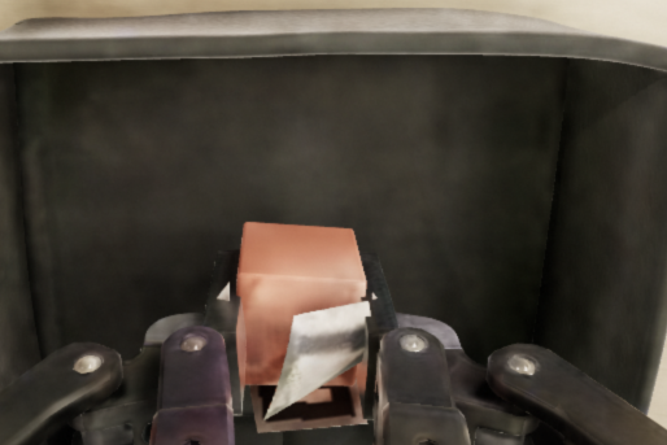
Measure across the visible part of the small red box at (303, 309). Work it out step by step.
True size ~ 4.7 cm
Edge pixels: (296, 224), (314, 427)
Apparent size = sqrt((314 - 296)**2 + (427 - 224)**2) = 204 px
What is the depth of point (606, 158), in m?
0.161
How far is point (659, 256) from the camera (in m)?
0.135
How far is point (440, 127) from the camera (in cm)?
18.4
